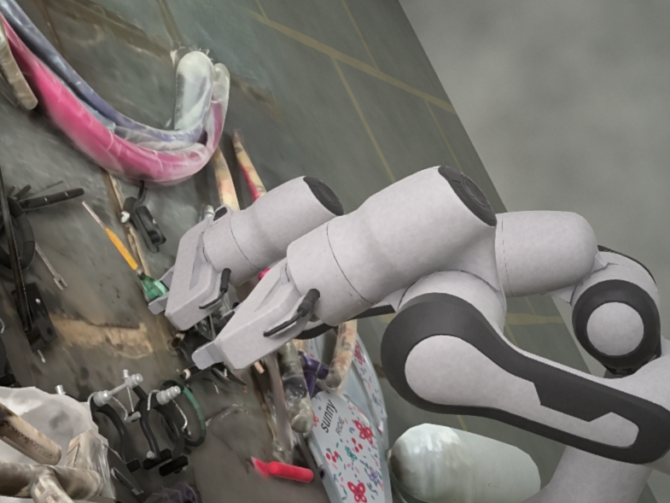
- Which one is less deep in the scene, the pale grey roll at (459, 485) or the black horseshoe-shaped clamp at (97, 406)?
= black horseshoe-shaped clamp
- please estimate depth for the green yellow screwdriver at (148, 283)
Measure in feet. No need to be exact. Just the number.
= 6
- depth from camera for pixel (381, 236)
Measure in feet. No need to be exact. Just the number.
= 4
